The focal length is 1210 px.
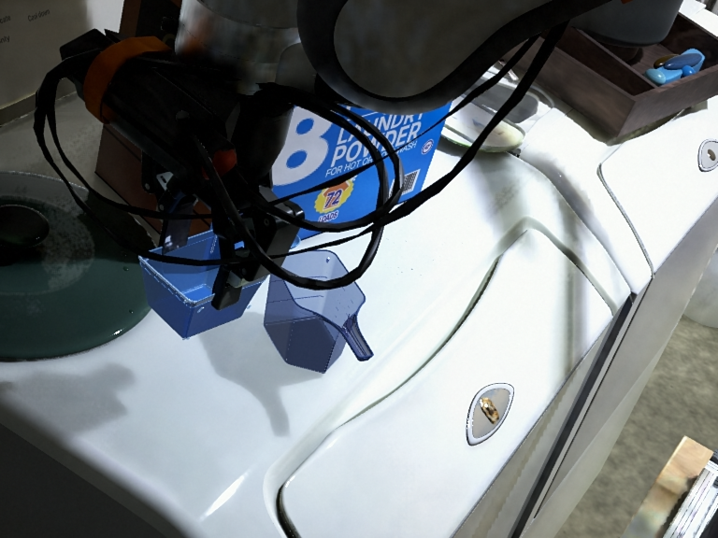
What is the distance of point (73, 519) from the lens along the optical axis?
889mm

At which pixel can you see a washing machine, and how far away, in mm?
[524, 340], 1171 mm

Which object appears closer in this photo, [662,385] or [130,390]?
[130,390]

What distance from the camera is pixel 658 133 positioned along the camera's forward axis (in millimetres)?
1524

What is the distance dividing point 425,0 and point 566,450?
1064 millimetres

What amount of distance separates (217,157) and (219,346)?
1.125 feet

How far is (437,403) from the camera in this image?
104.4 centimetres

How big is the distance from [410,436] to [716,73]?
78.3 centimetres

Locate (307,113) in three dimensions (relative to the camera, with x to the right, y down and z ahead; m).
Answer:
(-0.044, -0.131, 1.013)

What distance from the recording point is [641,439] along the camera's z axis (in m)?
2.502

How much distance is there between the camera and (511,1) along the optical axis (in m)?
0.583

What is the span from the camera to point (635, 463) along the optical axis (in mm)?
2437

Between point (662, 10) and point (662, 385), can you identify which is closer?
point (662, 10)

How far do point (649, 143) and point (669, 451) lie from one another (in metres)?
1.165

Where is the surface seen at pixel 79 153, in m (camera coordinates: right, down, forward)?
(-0.265, -0.110, 1.146)

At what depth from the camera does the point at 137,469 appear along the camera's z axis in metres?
0.858

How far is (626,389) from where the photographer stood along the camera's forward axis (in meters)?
1.884
